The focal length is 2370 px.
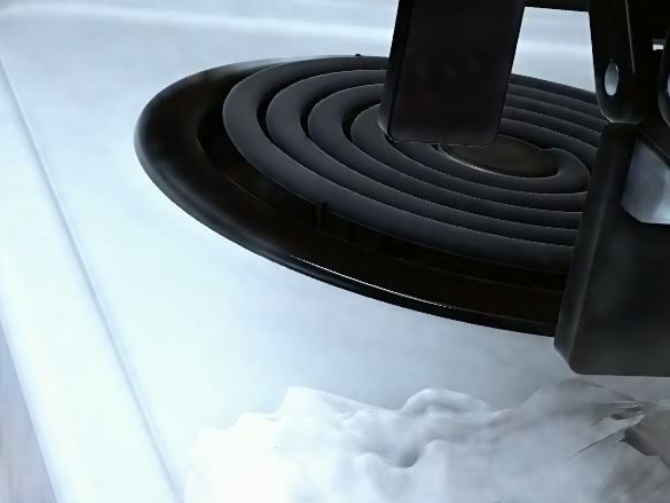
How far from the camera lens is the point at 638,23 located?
0.327 meters

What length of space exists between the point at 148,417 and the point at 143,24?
10.49 inches

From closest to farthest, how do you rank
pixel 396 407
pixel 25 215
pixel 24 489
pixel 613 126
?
pixel 613 126 → pixel 24 489 → pixel 396 407 → pixel 25 215

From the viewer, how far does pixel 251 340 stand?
0.509 meters

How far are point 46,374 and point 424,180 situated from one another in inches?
6.03

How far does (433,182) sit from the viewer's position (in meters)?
0.588

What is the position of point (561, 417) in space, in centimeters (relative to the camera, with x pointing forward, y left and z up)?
(45.0, -4.3, -3.1)

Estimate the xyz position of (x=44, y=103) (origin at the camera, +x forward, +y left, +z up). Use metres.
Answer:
(0.627, 0.077, 0.039)

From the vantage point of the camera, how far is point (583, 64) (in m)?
0.747

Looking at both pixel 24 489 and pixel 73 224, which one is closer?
pixel 24 489

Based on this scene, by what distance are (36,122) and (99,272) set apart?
0.096 meters

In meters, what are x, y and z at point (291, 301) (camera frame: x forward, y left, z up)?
(0.532, 0.010, -0.011)

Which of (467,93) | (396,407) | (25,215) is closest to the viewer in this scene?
(467,93)

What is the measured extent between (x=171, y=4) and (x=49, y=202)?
0.192 m

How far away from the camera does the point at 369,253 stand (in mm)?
552

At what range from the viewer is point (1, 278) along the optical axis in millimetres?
506

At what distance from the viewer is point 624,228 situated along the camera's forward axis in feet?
1.115

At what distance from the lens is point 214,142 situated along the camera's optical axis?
0.646 metres

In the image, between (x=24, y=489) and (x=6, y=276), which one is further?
(x=6, y=276)

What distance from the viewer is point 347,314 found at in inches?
20.89

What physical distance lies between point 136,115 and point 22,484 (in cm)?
18.9

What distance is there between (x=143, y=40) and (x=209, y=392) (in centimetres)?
23.2
